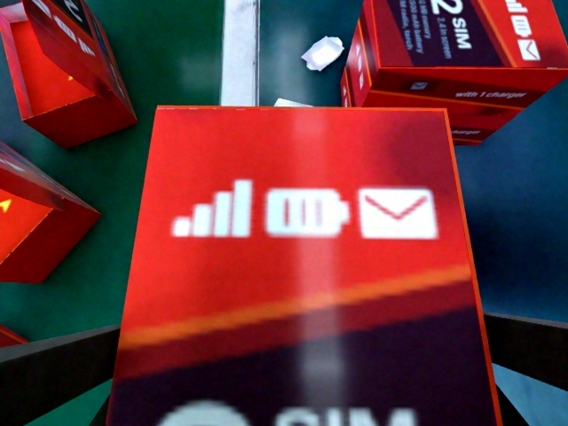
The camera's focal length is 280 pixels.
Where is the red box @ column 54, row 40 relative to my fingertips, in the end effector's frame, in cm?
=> 17.0 centimetres left, 14.2 centimetres up, 14.0 centimetres forward
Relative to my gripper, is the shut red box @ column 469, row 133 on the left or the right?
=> right
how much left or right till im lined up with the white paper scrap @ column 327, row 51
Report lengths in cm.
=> 4.7 centimetres right
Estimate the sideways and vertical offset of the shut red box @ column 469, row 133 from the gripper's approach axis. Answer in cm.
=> 17.9 centimetres right, 8.5 centimetres up
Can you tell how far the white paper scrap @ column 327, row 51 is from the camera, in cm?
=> around 32.7 centimetres
